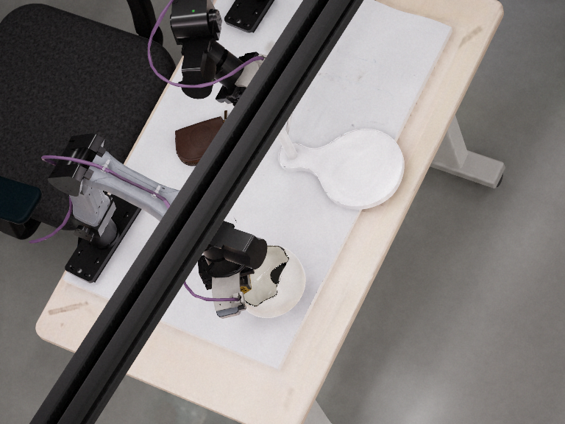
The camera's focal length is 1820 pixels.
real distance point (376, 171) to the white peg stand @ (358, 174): 0.04 metres
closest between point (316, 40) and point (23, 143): point (316, 40)
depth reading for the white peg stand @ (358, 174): 3.56 metres
